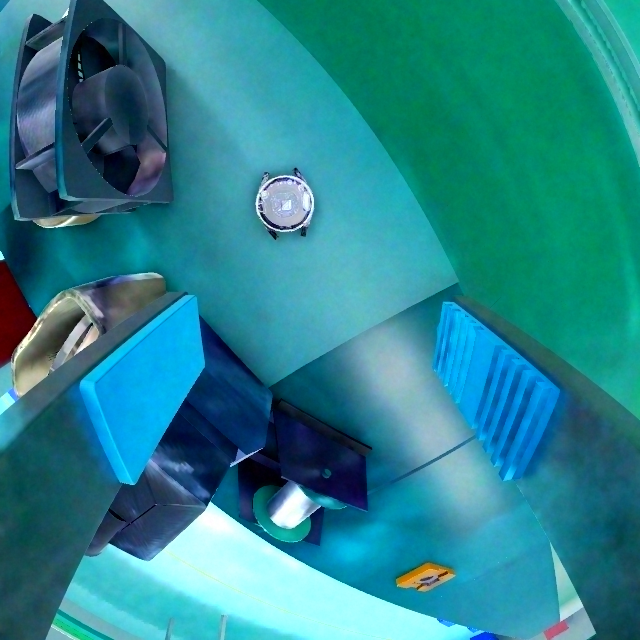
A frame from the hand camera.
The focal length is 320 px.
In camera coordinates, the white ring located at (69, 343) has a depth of 0.211 meters.
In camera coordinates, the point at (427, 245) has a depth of 0.236 meters.
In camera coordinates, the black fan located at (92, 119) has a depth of 0.116 meters.
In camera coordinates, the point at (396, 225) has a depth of 0.230 meters.
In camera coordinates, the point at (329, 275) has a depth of 0.241 meters.
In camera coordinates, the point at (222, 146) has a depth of 0.205 meters.
